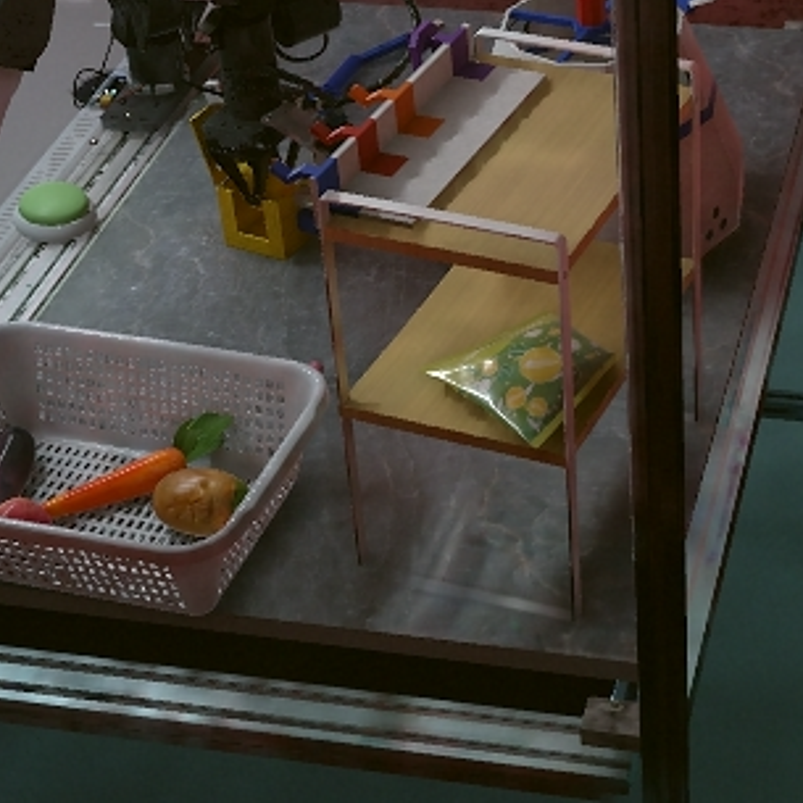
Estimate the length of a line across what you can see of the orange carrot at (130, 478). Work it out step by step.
True span ≈ 16.3 cm
Edges: (67, 516), (231, 420)
Span in the image = √((231 − 67)² + (516 − 420)²) = 190 px
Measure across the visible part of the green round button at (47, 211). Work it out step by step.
True span ≈ 8.7 cm
Edges: (13, 211), (97, 211)
Span in the image = 97 − 13 = 84 px
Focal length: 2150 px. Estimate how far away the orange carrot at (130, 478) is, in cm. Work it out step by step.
Depth = focal length × true span / span in the image = 2150 × 16.3 / 190 = 184.4 cm
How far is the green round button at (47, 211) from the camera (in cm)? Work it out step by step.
Depth = focal length × true span / span in the image = 2150 × 8.7 / 84 = 222.7 cm
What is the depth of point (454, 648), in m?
1.74
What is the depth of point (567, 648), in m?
1.72
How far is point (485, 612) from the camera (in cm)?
176.2
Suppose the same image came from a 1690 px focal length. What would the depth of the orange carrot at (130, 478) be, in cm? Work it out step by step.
Depth = focal length × true span / span in the image = 1690 × 16.3 / 190 = 145.0 cm
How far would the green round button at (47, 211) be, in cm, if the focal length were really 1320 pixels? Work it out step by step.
Depth = focal length × true span / span in the image = 1320 × 8.7 / 84 = 136.7 cm
